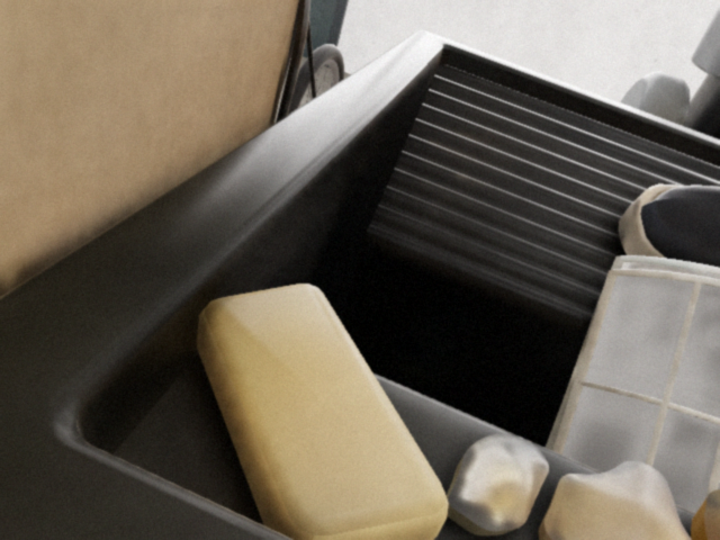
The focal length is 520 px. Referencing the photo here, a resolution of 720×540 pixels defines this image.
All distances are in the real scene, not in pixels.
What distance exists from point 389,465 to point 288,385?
3.4 cm

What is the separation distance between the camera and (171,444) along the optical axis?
13.9 centimetres

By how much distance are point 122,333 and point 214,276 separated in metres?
0.038

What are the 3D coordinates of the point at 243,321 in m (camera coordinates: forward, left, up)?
(0.154, 0.035, -0.015)

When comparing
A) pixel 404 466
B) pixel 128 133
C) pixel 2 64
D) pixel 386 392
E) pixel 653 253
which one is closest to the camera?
pixel 2 64

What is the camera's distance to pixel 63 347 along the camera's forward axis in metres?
0.120

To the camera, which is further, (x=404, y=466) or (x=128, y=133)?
(x=128, y=133)

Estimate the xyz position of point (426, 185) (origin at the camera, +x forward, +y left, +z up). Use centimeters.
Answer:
(47.9, -6.2, 7.9)

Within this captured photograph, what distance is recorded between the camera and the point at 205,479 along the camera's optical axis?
0.134 m

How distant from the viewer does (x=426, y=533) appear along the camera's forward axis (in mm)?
125

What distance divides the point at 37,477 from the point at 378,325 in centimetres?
39.5

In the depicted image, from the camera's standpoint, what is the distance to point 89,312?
0.130m

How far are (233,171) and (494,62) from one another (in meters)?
0.432

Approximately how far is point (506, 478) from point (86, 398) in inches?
4.54

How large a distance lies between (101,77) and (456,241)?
1.159 feet

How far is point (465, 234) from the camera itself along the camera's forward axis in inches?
18.12

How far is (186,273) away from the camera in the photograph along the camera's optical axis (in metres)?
0.152

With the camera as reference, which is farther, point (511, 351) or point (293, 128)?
point (511, 351)

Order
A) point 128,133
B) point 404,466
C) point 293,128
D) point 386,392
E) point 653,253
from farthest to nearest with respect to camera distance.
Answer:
point 653,253 → point 293,128 → point 386,392 → point 128,133 → point 404,466

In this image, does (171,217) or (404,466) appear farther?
(171,217)

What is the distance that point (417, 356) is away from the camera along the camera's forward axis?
1.598 feet

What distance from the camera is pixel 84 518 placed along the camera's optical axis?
93mm

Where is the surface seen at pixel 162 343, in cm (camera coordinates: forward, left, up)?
(14.1, 5.4, -2.0)
